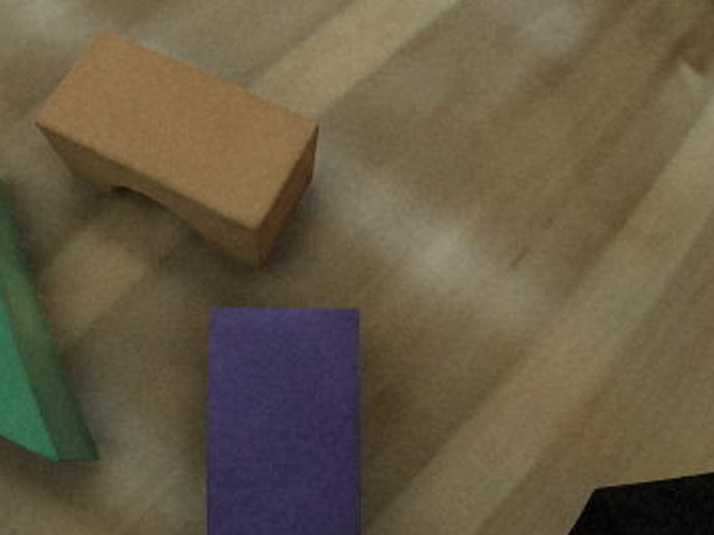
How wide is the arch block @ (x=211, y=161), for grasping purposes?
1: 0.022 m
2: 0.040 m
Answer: 2
